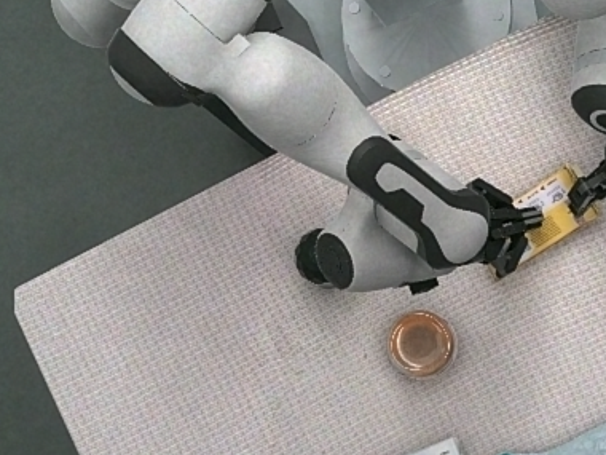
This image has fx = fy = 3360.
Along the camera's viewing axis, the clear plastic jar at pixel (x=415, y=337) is 13.5 feet out.
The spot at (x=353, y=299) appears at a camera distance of 13.8 feet.
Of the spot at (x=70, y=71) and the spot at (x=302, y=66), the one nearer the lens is the spot at (x=302, y=66).
